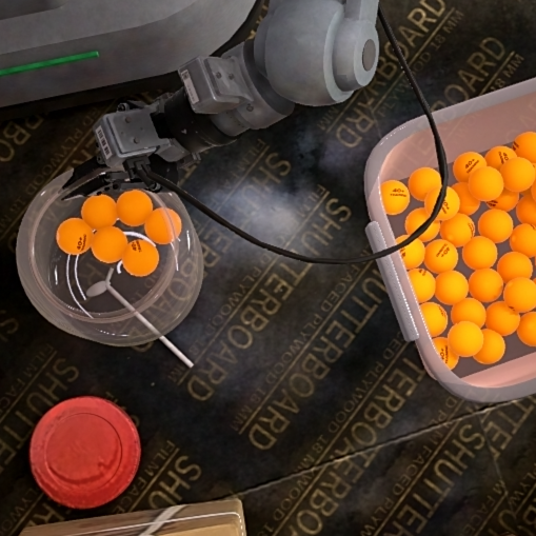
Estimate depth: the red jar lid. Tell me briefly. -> 129 cm or so.
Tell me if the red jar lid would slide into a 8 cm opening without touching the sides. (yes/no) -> no
